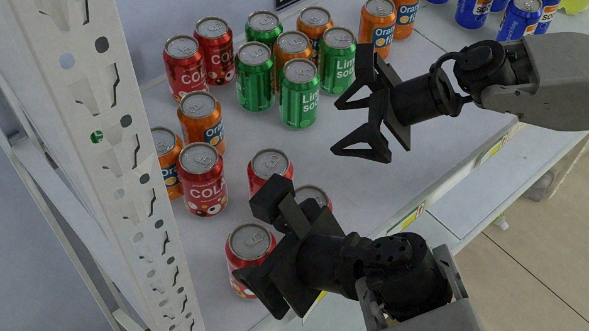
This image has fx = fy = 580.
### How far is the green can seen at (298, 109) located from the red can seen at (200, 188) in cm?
~22.9 cm.

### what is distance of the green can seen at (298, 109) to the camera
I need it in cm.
~95.8 cm.

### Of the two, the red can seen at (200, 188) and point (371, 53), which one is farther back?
The red can seen at (200, 188).

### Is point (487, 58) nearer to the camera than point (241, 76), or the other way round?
Point (487, 58).

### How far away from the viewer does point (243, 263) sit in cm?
~73.2 cm.

